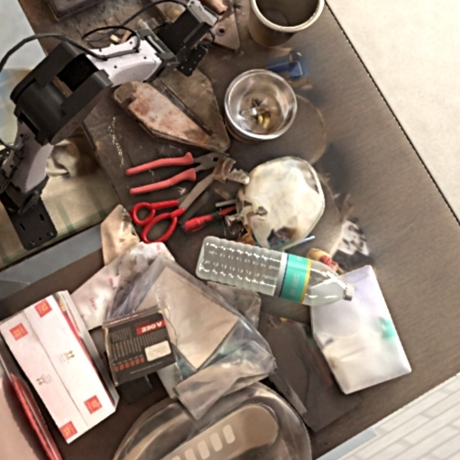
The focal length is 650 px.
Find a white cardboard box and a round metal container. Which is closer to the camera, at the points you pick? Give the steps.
White cardboard box: pixel (59, 341), depth ≈ 109.1 cm
Round metal container: pixel (258, 101), depth ≈ 130.9 cm
Comparison: 109.1 < 130.9
Answer: white cardboard box
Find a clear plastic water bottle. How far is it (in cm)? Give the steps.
Pixel: (317, 279)
Edge pixels: (200, 255), (346, 291)
Apparent size = sqrt((346 - 200)^2 + (291 - 255)^2) = 150 px
True size ≈ 26.8 cm
Depth = focal length * true size / apparent size = 650 * 26.8 / 150 = 116.1 cm
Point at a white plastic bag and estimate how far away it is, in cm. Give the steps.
Pixel: (299, 200)
Edge pixels: (277, 157), (283, 249)
Apparent size = sqrt((283 - 277)^2 + (249 - 157)^2) = 92 px
True size ≈ 17.5 cm
Depth = focal length * true size / apparent size = 650 * 17.5 / 92 = 123.6 cm
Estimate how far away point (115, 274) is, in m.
1.226
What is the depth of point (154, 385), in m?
1.210
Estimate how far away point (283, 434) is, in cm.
111.2
